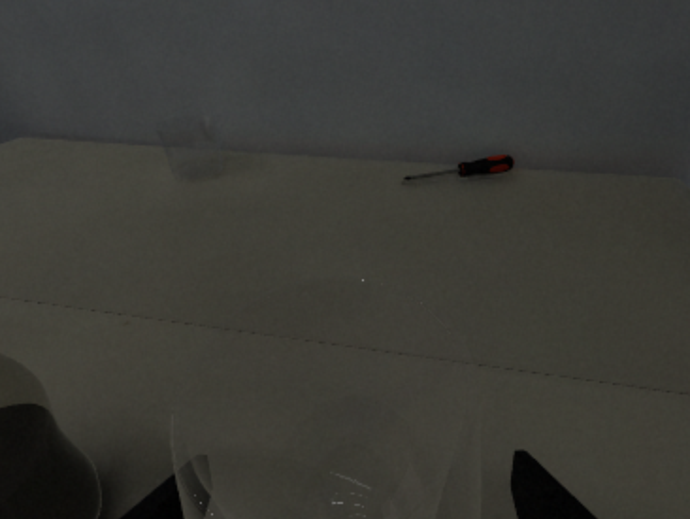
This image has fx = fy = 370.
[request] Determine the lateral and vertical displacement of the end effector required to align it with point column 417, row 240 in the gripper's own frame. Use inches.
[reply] right: 2.0, then down: 1.7
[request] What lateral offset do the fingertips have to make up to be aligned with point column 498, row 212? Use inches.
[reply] right: 6.3
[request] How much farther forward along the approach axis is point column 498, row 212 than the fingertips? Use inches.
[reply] 15.0
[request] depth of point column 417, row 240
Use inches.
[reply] 16.7
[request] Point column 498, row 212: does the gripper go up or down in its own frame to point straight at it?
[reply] down
